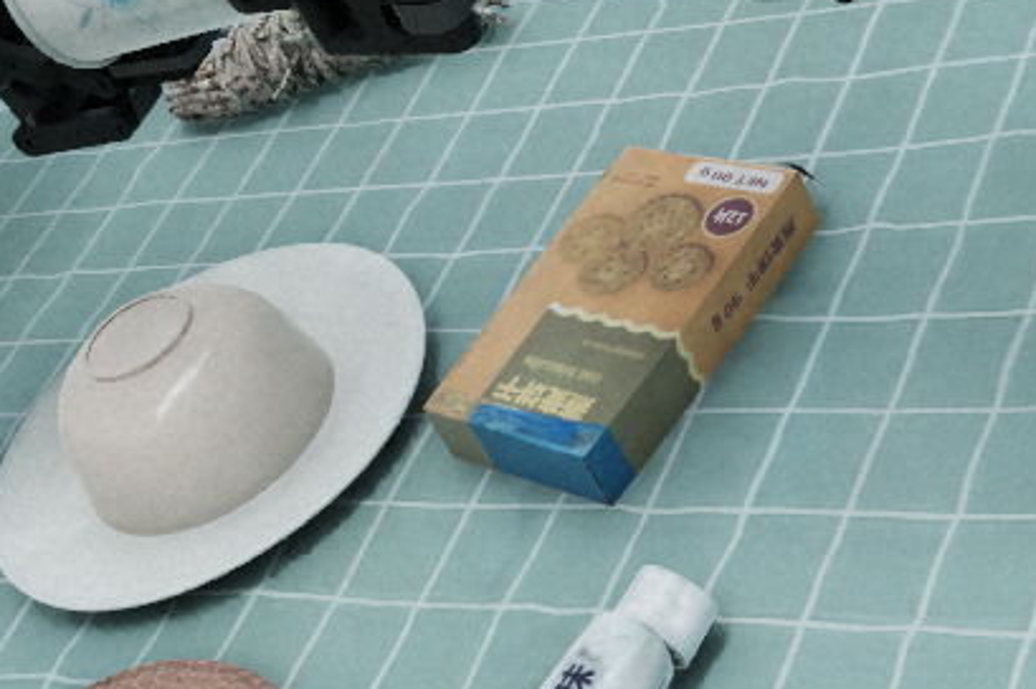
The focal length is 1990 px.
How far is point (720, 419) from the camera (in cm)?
72.4
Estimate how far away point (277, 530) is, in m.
0.76
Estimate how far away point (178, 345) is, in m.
0.78
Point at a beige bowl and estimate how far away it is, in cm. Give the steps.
Pixel: (244, 371)
Edges: (88, 501), (280, 309)
Apparent size = sqrt((280 - 88)**2 + (501 - 309)**2) = 272 px
Physical size ~ 10.9 cm
Distance = focal length * physical size / apparent size = 1990 * 10.9 / 272 = 79.7 cm
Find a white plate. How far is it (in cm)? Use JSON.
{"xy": [360, 297], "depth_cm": 84.3}
